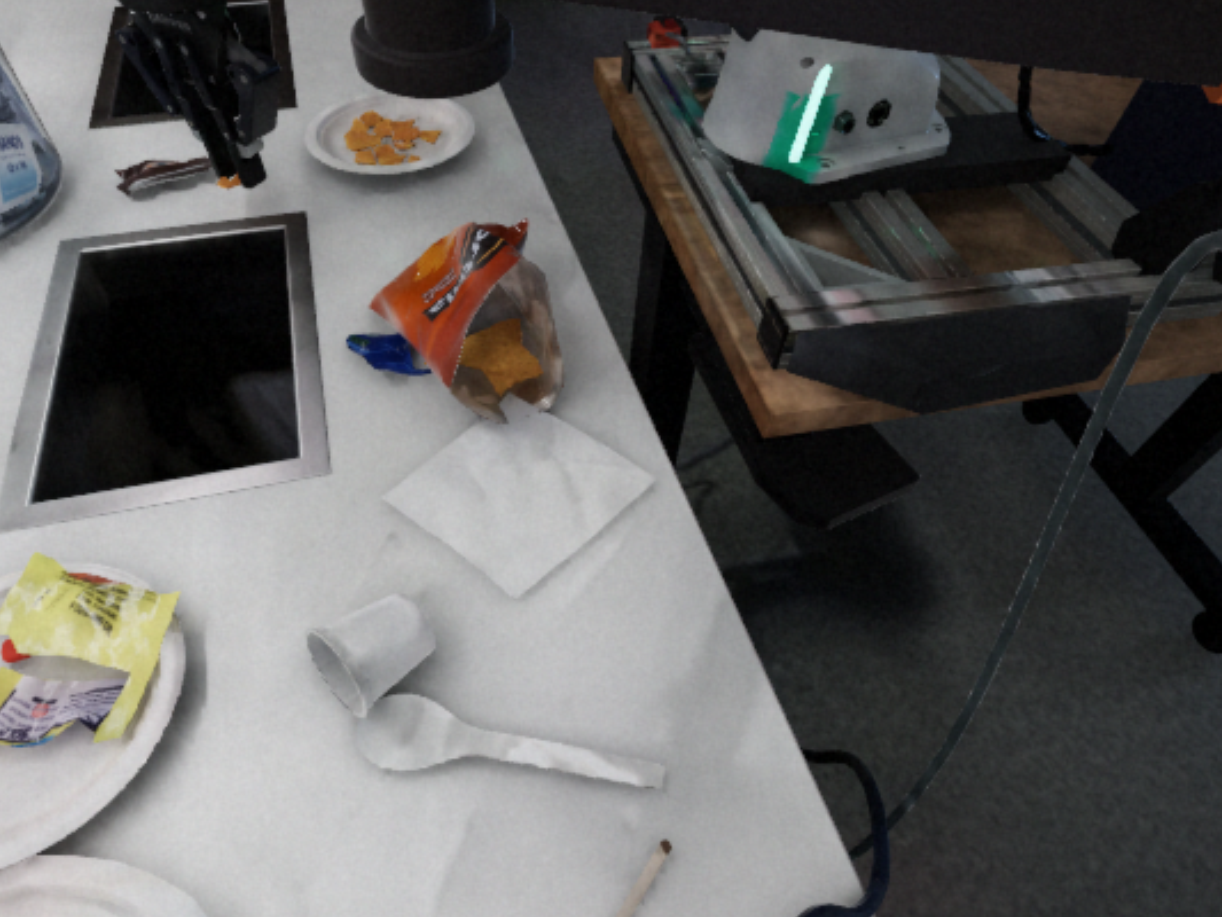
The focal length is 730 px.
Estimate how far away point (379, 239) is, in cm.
58.7
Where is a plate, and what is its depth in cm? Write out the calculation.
Location: (319, 136)
Edge pixels: (305, 132), (474, 132)
Span in the image = 474 - 305 = 169 px
Real span ≈ 15.0 cm
Depth = focal length × real span / span in the image = 730 × 15.0 / 169 = 64.8 cm
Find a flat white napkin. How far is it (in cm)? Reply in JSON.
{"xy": [521, 503], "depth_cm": 42.8}
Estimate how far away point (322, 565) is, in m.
0.407
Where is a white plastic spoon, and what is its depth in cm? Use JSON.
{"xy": [402, 732], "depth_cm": 35.0}
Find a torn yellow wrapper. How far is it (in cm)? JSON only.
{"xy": [108, 631], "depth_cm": 35.8}
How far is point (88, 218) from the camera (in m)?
0.595
